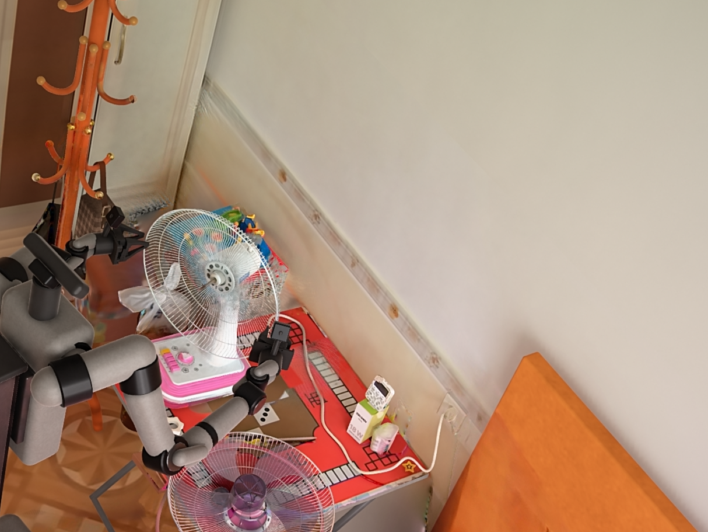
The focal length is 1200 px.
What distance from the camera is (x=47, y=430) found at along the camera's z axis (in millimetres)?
2590

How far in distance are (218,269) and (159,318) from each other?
527mm

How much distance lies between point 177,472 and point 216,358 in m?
0.754

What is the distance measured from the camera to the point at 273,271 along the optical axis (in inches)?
143.34

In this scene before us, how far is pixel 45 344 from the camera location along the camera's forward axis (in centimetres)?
239.9

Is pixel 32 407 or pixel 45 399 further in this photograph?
pixel 32 407

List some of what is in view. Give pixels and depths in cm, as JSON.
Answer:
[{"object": "power cord", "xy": [283, 315], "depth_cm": 358.8}, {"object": "orange coat stand", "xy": [74, 172], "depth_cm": 333.0}, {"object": "purple clear fan blade", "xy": [254, 528], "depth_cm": 297.7}, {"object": "white green carton", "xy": [367, 411], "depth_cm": 324.5}]

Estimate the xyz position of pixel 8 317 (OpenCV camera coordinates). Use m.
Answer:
(-0.712, 0.106, 2.465)

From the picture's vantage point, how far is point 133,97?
10.442ft

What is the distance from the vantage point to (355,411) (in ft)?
10.765

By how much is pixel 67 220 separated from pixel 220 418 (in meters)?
1.022

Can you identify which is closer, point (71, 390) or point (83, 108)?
point (71, 390)

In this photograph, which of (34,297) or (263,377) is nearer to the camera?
(34,297)

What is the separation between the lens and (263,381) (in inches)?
111.34

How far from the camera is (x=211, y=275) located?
121.21 inches

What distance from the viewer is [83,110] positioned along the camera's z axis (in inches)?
122.94

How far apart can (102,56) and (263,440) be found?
1090 millimetres

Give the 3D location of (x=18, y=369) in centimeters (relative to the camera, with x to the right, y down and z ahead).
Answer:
(-67.8, 20.8, 241.7)
